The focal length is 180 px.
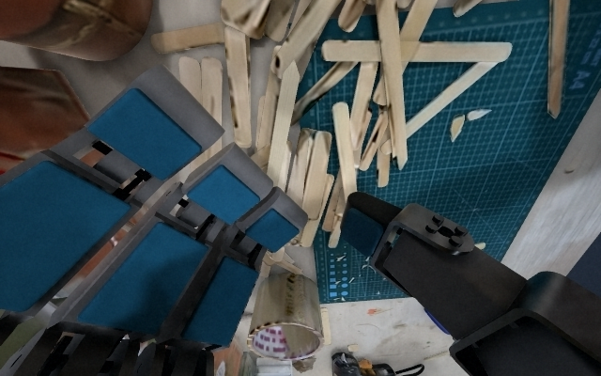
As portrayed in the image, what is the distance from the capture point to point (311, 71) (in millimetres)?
129

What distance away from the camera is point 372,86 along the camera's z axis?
0.429 ft

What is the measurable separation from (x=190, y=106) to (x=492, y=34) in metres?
0.189

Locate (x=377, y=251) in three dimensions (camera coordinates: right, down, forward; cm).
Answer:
(3.8, 3.1, 8.9)

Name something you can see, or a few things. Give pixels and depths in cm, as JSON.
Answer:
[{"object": "long popsicle stick", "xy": [279, 140], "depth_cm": 14.2}, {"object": "round holder", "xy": [292, 334], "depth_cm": 23.7}]

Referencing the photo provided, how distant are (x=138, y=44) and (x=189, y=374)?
0.188m

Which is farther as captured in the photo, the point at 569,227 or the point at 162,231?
the point at 569,227

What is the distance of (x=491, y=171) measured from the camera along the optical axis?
6.59 inches

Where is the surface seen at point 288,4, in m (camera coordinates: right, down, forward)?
(-0.007, -0.113, 0.113)

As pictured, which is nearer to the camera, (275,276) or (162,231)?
(162,231)

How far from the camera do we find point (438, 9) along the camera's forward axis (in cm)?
11.5

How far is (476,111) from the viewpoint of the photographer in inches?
5.55

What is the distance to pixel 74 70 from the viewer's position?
129 millimetres

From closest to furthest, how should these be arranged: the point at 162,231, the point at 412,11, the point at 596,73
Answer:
1. the point at 162,231
2. the point at 412,11
3. the point at 596,73

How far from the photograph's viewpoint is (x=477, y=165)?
0.540 ft

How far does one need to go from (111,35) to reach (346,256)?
10.20 inches

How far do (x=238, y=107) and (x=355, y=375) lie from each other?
464mm

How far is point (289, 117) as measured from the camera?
134mm
